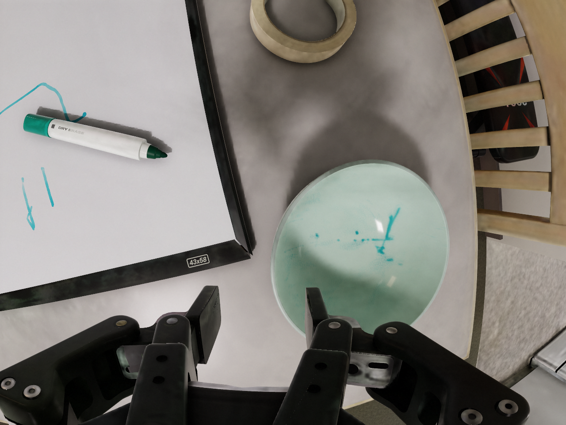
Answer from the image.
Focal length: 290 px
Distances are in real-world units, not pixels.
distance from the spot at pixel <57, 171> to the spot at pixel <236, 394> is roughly 26.7 cm
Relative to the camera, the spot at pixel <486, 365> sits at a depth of 135.0 cm.
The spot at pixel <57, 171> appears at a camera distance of 21.7 cm.
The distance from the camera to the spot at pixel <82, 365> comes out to 6.6 cm.
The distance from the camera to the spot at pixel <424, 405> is 6.7 cm.
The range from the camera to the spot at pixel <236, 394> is 6.2 cm.
